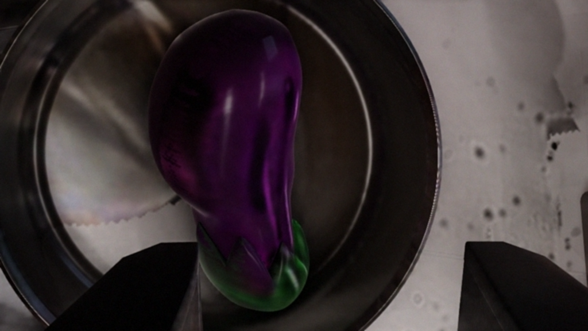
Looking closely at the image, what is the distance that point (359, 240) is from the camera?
16.9 cm

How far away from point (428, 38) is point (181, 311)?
128 millimetres

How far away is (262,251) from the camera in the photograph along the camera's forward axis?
0.463 feet

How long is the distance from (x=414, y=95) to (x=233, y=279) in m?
0.056

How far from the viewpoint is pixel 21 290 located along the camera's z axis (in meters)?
0.130

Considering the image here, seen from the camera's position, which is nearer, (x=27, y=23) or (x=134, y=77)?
(x=27, y=23)

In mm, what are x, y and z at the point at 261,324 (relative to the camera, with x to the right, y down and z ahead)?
(-8, 39, 165)

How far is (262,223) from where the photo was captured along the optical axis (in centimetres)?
13.9

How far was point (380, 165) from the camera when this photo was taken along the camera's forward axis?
0.168 metres

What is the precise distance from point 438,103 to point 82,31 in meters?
0.098

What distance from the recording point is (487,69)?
0.625 ft

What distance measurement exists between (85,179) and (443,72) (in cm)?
10.1

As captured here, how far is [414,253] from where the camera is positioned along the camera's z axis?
146mm

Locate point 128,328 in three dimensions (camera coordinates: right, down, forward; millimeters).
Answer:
(-20, 19, 79)

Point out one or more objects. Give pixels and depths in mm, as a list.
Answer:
- purple eggplant [200,107]: 125 mm

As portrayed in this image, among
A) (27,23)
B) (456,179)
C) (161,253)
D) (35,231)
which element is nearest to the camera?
(161,253)

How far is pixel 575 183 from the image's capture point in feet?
0.651

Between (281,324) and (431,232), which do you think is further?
(431,232)
